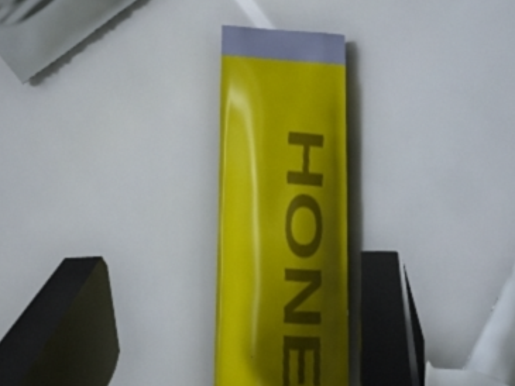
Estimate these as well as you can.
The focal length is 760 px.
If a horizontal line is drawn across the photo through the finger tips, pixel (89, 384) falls below it.
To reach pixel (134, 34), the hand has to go left.
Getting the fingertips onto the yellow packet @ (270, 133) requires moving 2 millimetres to the right, 14 millimetres up and 39 millimetres forward.
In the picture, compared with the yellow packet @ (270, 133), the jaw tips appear lower.
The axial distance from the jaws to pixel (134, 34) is 56 millimetres.
